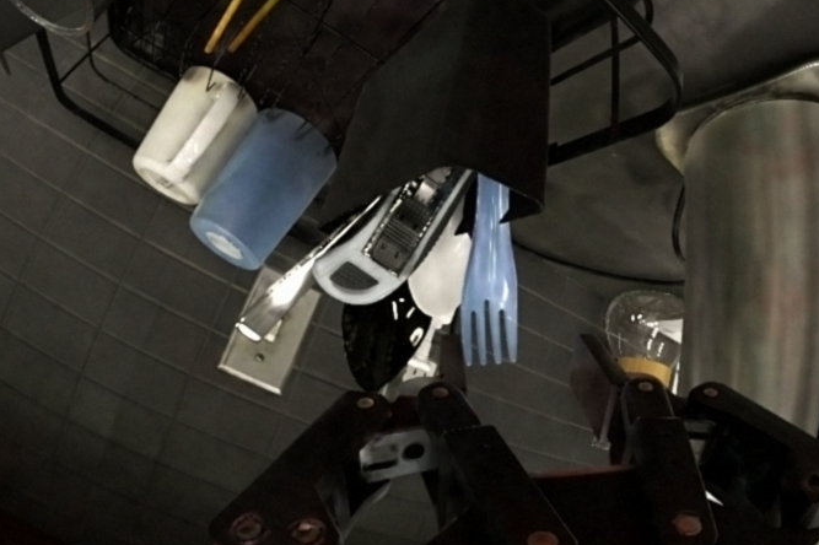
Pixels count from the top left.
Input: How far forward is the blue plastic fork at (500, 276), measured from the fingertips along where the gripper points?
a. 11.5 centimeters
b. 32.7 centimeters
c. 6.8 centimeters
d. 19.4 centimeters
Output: c
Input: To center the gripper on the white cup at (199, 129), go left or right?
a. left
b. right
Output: a
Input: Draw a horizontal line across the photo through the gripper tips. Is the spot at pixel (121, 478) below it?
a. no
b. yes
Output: b
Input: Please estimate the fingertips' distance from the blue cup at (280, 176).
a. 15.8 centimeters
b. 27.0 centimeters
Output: b
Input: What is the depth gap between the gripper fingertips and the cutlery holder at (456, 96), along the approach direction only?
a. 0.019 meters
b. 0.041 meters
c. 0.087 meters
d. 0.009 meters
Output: b
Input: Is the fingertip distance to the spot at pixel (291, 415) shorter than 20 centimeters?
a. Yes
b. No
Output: b
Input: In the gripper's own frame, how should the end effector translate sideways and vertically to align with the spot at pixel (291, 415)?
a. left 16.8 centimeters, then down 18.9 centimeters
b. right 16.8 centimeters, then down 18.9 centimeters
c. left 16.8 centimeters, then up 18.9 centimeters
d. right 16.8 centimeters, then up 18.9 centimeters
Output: a
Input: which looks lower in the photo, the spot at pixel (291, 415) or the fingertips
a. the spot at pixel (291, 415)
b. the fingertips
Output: a
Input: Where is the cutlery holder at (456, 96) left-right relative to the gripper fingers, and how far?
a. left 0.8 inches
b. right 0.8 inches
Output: a
